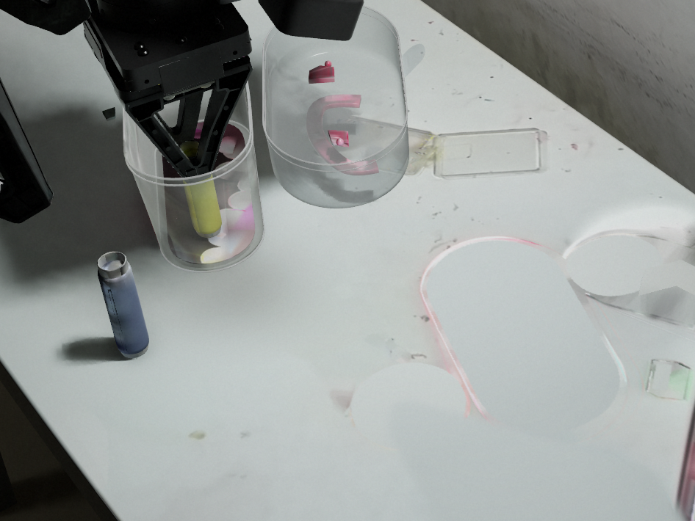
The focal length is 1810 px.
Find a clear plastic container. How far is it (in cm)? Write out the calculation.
Pixel: (359, 144)
Edges: (262, 106), (407, 106)
Size in the image = 407 - 262 = 145 px
True size ≈ 8.1 cm
Distance from the camera = focal length * true size / size in the image = 1810 * 8.1 / 145 = 101.1 cm
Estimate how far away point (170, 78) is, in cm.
86.5
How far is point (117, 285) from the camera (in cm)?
89.2
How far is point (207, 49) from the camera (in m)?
0.864
